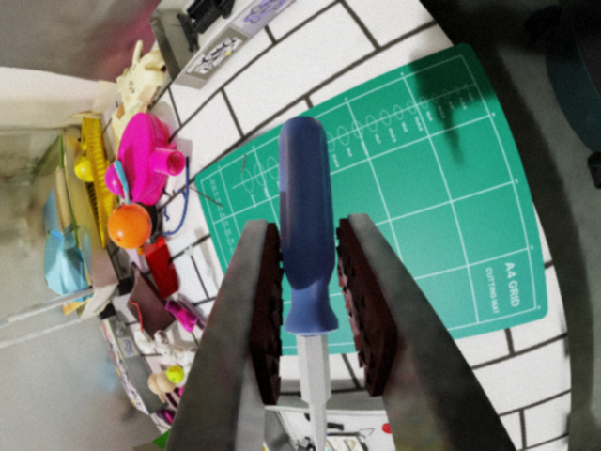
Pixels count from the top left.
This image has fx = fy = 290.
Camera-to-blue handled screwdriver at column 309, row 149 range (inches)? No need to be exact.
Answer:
3
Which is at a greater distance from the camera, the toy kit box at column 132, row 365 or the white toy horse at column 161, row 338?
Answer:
toy kit box
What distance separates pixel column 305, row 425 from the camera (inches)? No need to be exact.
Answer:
12
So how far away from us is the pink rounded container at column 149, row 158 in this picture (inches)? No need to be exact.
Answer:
12
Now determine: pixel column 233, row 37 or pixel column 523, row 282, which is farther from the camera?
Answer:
pixel column 233, row 37
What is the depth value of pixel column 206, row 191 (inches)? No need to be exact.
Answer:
12
